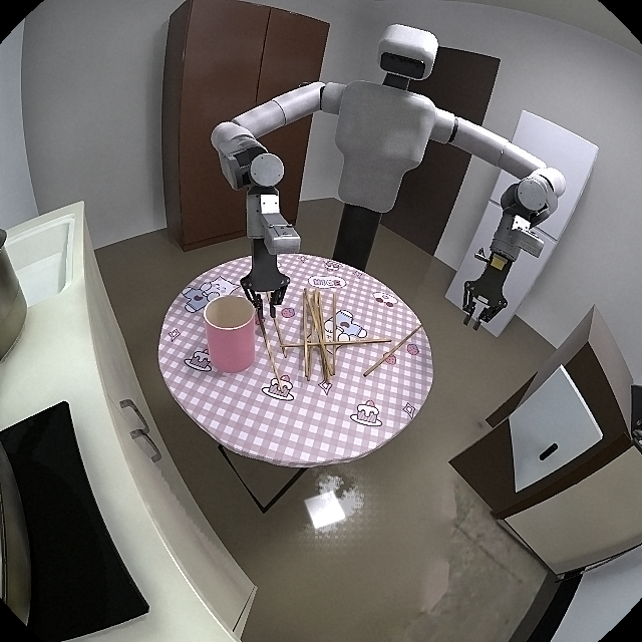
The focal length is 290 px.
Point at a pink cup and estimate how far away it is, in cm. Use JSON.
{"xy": [233, 331], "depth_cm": 42.5}
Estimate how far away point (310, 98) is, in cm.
65.1
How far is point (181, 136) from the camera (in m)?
1.475
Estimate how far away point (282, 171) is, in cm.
44.5
